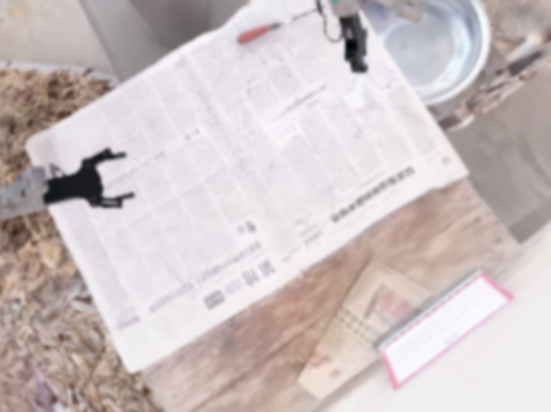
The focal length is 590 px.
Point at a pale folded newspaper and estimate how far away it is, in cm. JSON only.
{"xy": [387, 296], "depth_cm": 115.4}
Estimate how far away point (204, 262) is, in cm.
119.6
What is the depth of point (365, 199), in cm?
119.4
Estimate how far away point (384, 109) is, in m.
1.223
